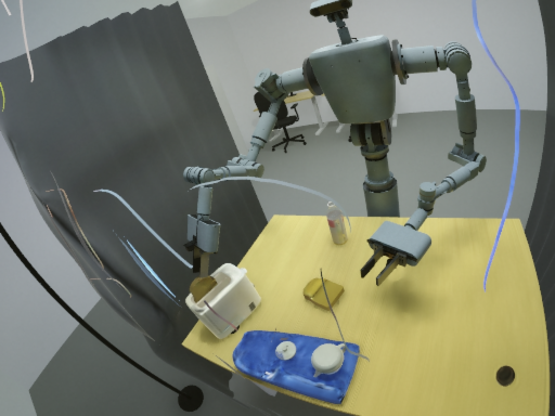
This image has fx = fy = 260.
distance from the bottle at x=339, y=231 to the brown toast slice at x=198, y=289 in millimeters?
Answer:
about 567 mm
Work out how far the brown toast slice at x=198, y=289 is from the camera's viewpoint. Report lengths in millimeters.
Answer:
about 797 mm
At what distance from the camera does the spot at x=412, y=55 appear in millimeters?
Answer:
about 666 mm
